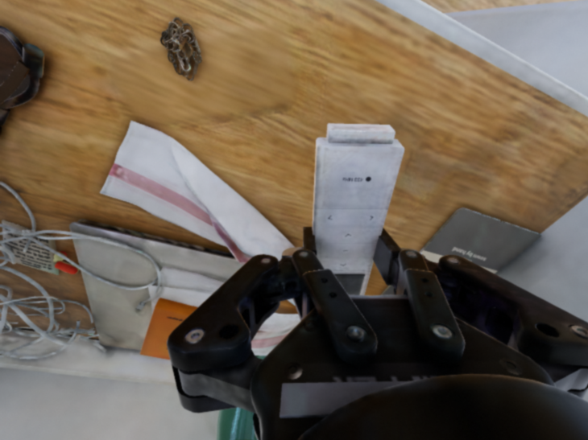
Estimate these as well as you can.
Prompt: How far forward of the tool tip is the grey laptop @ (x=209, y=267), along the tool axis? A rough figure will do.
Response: Approx. 13 centimetres

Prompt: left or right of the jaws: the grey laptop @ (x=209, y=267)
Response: Left

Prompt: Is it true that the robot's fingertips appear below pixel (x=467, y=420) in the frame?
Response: No

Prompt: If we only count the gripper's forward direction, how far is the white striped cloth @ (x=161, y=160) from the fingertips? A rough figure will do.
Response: Approx. 9 centimetres

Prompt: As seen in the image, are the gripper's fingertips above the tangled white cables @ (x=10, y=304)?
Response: Yes

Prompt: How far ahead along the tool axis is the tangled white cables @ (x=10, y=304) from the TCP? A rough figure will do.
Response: Approx. 12 centimetres

